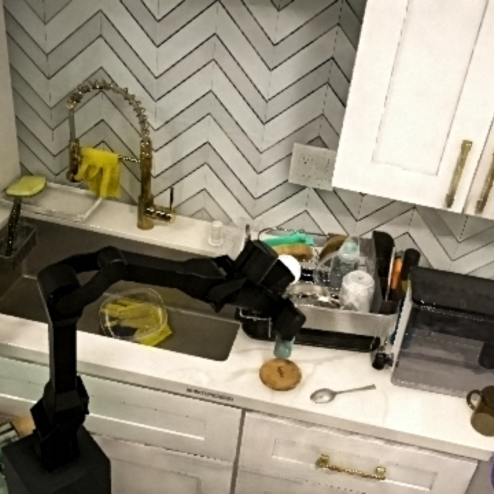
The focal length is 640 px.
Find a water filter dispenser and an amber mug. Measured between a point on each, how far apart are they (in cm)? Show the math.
Water filter dispenser: pixel (459, 362), depth ≈ 141.7 cm
Amber mug: pixel (489, 402), depth ≈ 135.6 cm
Offset across the image ≈ 8.9 cm
Depth offset = 141.7 - 135.6 = 6.1 cm
Straight-line distance = √(offset across the image² + depth offset²) = √(8.9² + 6.1²) = 10.8 cm
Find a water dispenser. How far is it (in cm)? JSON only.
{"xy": [471, 295], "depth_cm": 137.0}
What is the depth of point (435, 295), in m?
1.350
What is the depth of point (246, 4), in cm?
156.7
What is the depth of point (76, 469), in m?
1.165
